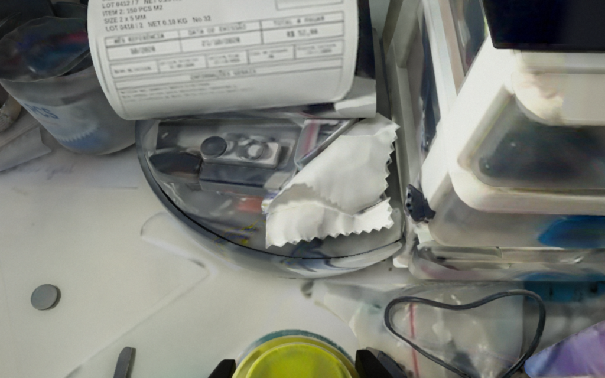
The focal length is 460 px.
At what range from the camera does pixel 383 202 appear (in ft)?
0.725

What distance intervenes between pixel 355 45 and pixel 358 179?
6.0cm

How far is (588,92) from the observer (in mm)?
124

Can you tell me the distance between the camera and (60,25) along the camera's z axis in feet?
0.759

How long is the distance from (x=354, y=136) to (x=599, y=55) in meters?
0.112

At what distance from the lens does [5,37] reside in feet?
0.747

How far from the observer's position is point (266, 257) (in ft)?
0.750

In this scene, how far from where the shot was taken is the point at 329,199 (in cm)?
20.9

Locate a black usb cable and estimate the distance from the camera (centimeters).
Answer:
(508, 293), 22.9 centimeters

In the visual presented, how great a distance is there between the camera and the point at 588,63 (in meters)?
0.126

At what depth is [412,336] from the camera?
9.56 inches

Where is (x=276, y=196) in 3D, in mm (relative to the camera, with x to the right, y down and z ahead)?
(-12, 4, 208)

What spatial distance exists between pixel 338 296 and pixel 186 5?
166 mm

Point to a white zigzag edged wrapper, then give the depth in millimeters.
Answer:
(360,151), 219 millimeters

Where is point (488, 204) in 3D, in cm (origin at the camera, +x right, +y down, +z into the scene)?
(6.8, 0.6, 16.7)

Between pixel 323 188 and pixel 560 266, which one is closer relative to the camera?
pixel 323 188

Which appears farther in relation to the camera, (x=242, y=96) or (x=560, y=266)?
(x=560, y=266)

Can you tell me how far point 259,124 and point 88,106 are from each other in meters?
0.102

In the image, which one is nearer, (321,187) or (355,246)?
(321,187)
